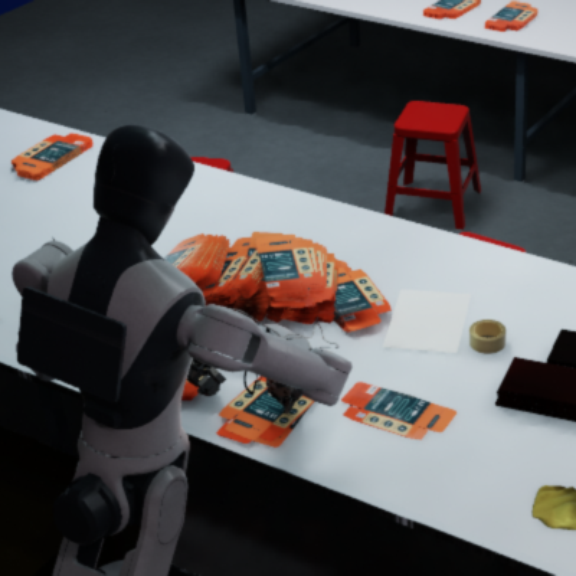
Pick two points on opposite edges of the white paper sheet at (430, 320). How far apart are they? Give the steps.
Real size ≈ 20.9 cm
Edges: (391, 318), (463, 323)
Apparent size = √((463 - 391)² + (323 - 318)²) = 72 px
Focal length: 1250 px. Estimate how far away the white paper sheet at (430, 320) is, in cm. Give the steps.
Depth = focal length × real size / apparent size = 1250 × 20.9 / 72 = 362.8 cm
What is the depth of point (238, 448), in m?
3.163
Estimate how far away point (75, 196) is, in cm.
425.6
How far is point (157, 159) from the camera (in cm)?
255.4
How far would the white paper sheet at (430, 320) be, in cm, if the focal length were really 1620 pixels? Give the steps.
Depth = focal length × real size / apparent size = 1620 × 20.9 / 72 = 470.2 cm
